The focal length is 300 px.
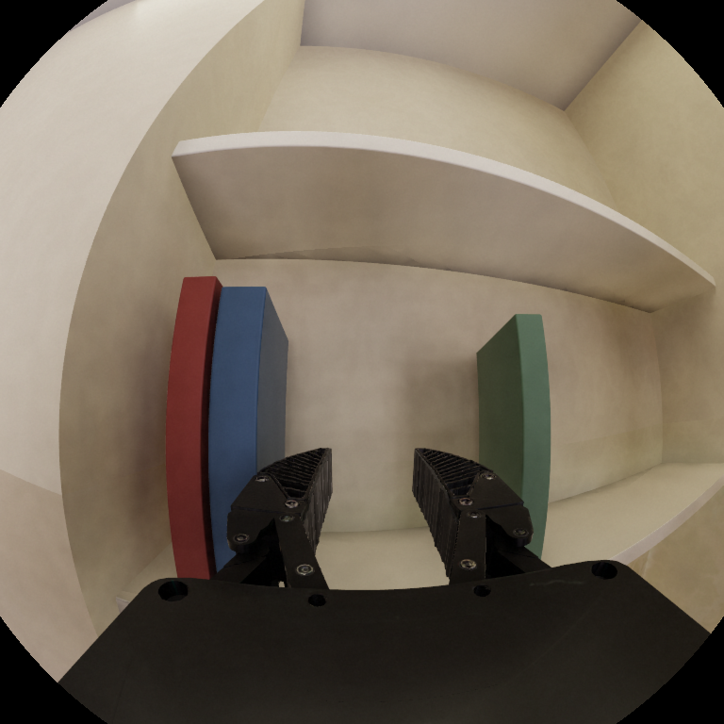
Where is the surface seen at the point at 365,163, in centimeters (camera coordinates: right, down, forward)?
(0.3, -16.8, 22.1)

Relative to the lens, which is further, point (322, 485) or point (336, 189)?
point (336, 189)

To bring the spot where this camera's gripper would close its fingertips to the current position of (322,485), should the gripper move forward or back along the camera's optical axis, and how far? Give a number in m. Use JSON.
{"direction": "back", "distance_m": 0.032}

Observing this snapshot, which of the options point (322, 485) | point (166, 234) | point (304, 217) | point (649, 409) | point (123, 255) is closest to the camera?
point (322, 485)

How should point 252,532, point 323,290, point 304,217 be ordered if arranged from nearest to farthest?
point 252,532 < point 304,217 < point 323,290

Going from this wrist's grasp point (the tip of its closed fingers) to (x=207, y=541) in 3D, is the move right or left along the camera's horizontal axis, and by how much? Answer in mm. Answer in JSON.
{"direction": "left", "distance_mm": 112}

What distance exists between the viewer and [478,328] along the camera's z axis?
1.329ft

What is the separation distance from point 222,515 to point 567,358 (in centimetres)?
50.9

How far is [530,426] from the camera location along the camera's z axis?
209mm

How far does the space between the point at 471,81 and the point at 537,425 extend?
93.0 centimetres

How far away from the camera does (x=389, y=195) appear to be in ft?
0.86

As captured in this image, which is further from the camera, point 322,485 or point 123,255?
point 123,255

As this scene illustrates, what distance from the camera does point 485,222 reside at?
0.29 meters

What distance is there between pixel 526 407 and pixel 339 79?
75.6cm

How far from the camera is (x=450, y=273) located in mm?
415

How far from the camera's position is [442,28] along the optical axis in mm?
443

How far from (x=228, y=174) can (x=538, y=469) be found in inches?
14.27

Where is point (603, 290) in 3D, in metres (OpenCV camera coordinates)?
(0.440, -0.130, 0.422)

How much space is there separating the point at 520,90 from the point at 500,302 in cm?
85.5

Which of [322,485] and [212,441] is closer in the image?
[322,485]

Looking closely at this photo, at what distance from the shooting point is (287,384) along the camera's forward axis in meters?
0.36

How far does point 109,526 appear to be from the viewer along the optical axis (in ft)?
0.45

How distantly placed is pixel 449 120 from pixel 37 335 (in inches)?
29.31

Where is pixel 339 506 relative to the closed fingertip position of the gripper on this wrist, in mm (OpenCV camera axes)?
(-32, 116, 183)

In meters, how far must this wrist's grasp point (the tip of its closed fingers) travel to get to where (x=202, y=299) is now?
0.16

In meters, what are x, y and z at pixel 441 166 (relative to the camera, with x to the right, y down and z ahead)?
(0.068, -0.168, 0.219)

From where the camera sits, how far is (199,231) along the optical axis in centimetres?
29.2
